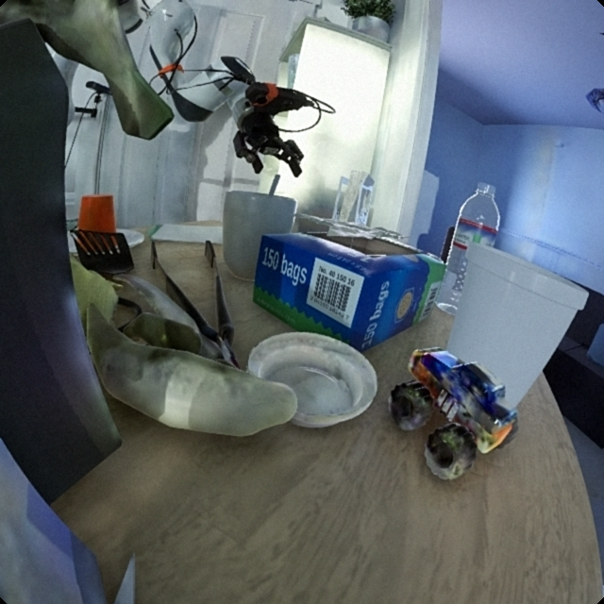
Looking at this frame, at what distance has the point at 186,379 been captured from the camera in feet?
0.42

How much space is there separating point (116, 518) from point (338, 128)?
0.94m

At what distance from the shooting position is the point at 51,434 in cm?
6.3

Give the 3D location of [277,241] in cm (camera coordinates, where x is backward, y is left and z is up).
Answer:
(-27.0, 2.3, 5.7)

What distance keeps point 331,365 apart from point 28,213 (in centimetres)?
20.5

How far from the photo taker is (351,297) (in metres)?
0.22

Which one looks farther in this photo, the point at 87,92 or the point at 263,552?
the point at 87,92

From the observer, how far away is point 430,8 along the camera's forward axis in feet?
1.63

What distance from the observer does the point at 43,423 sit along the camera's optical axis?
0.200 ft

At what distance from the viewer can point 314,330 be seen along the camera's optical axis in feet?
0.83

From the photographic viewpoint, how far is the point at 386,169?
0.78m

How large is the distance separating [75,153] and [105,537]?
1518 millimetres

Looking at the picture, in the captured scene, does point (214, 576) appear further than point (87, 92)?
No

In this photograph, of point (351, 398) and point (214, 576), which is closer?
point (214, 576)

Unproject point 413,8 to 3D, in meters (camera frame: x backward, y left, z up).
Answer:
(-0.535, -0.355, 0.931)

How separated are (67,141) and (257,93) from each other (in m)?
1.15

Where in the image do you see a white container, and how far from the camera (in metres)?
[500,319], 0.165 metres

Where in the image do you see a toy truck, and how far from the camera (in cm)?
(474,413), 13.8 cm

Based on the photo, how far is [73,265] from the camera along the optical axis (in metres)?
0.20
